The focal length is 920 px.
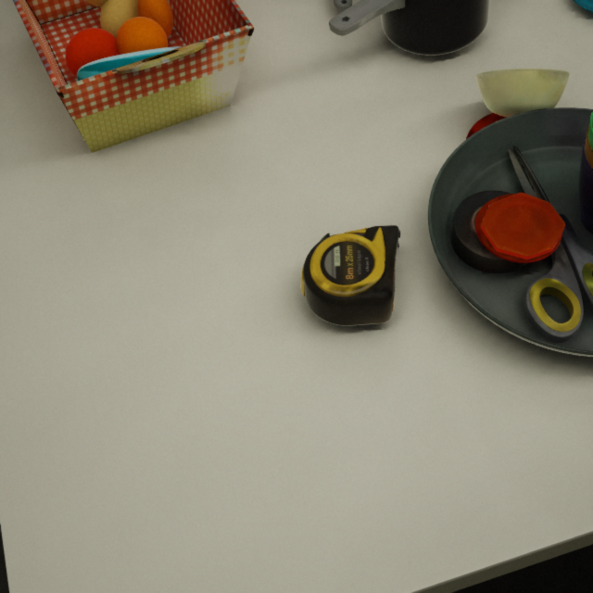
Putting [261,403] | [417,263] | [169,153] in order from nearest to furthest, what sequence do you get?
1. [261,403]
2. [417,263]
3. [169,153]

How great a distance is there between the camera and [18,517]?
651 millimetres

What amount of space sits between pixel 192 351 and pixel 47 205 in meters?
0.218

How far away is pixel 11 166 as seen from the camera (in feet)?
2.850

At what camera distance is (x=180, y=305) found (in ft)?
2.489

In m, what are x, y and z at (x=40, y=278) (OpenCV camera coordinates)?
(-0.217, -0.015, 0.783)

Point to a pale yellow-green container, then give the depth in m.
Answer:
(536, 88), 0.792 m

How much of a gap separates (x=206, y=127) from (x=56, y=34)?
0.738ft

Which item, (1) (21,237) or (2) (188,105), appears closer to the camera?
(1) (21,237)

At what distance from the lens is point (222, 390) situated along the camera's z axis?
70.7 cm

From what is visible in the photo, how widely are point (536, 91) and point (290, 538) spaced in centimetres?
43.3

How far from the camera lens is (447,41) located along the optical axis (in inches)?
35.65

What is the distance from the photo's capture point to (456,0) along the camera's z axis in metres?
0.868

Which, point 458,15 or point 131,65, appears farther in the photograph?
point 458,15

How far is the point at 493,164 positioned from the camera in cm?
81.1

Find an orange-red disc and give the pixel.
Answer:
(484, 208)

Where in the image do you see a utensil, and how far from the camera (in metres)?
(578, 262), 0.737 metres

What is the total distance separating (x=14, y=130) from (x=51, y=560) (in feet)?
1.470

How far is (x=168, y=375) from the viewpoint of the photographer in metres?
0.717

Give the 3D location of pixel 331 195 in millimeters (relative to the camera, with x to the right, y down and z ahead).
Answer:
(31, -90, 825)
